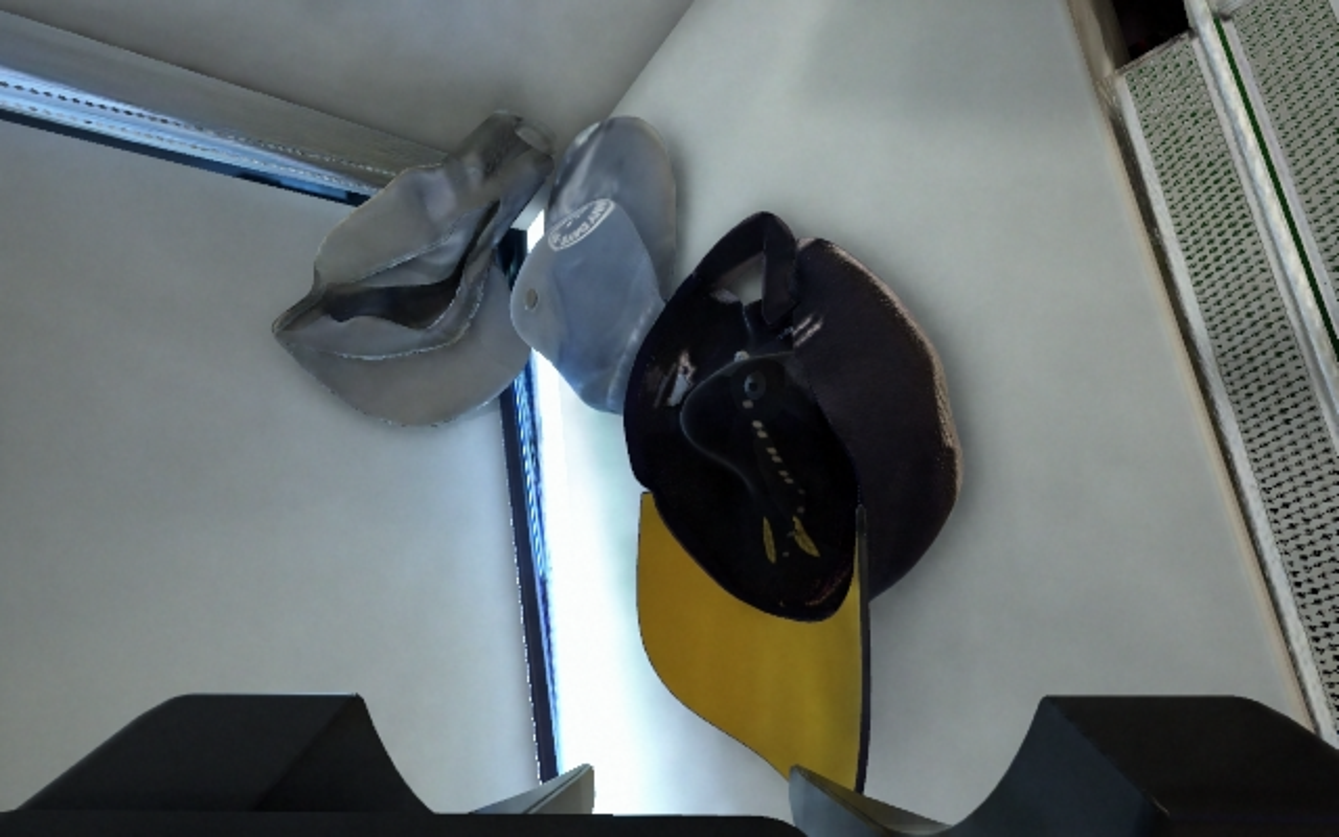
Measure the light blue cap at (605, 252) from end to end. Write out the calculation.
Real size ≈ 18.9 cm
Edges: (560, 374), (653, 127)
Size in the image = sqrt((653 - 560)^2 + (374 - 127)^2) = 264 px
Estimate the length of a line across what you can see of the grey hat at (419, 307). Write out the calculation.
Real size ≈ 24.4 cm
Edges: (334, 393), (539, 188)
Size in the image = sqrt((539 - 334)^2 + (393 - 188)^2) = 290 px
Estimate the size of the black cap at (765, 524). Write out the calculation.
Real size ≈ 25.6 cm
Edges: (703, 719), (851, 255)
Size in the image = sqrt((851 - 703)^2 + (719 - 255)^2) = 487 px
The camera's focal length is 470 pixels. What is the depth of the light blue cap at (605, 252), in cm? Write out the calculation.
Distance from the camera = focal length * real size / size in the image = 470 * 18.9 / 264 = 33.6 cm
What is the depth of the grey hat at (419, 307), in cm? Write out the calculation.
Distance from the camera = focal length * real size / size in the image = 470 * 24.4 / 290 = 39.5 cm
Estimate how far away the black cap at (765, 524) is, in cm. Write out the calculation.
Distance from the camera = focal length * real size / size in the image = 470 * 25.6 / 487 = 24.7 cm
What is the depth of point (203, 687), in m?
0.298
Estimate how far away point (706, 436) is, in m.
0.258
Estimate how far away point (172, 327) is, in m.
0.349
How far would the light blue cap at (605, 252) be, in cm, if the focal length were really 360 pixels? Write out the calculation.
Distance from the camera = focal length * real size / size in the image = 360 * 18.9 / 264 = 25.8 cm
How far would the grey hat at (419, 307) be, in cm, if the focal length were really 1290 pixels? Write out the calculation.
Distance from the camera = focal length * real size / size in the image = 1290 * 24.4 / 290 = 108.5 cm
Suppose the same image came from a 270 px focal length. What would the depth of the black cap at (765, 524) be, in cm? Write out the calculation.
Distance from the camera = focal length * real size / size in the image = 270 * 25.6 / 487 = 14.2 cm
